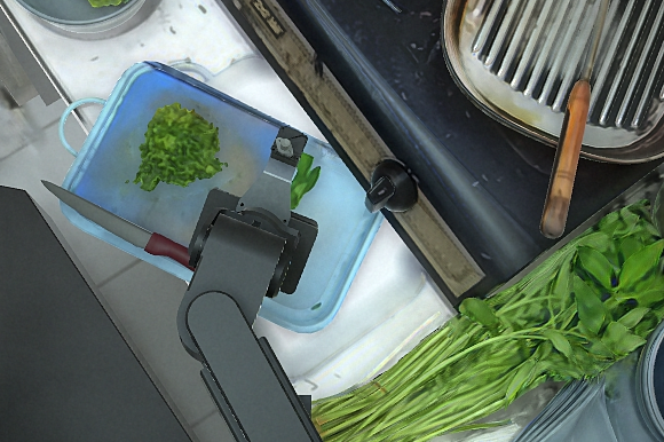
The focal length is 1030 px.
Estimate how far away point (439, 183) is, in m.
0.977
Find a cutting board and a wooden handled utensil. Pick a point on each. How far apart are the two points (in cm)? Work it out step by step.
Cutting board: at (159, 212), depth ≈ 102.5 cm
Wooden handled utensil: at (577, 121), depth ≈ 90.5 cm
Offset across the image ≈ 39.8 cm
Depth offset = 102.5 − 90.5 = 12.0 cm
Total distance = √(offset across the image² + depth offset²) = √(39.8² + 12.0²) = 41.6 cm
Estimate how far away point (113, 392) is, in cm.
155.9
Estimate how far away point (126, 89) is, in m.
1.043
